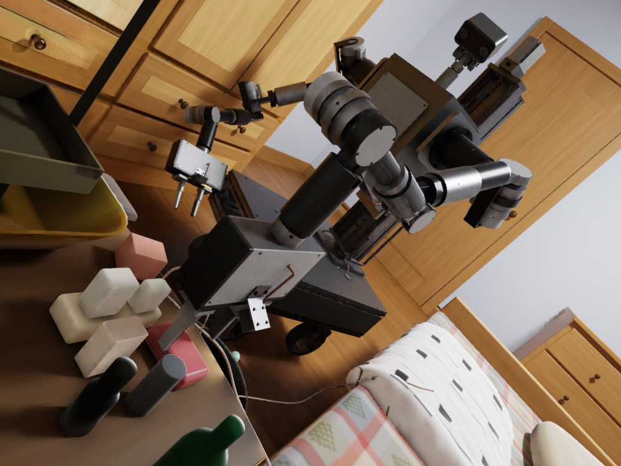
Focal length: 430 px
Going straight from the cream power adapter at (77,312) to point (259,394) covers 978 mm.
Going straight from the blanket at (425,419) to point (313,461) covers 336 mm.
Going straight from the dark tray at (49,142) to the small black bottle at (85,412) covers 328 mm.
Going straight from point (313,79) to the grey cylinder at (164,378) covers 1762 mm.
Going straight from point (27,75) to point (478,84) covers 1295 mm.
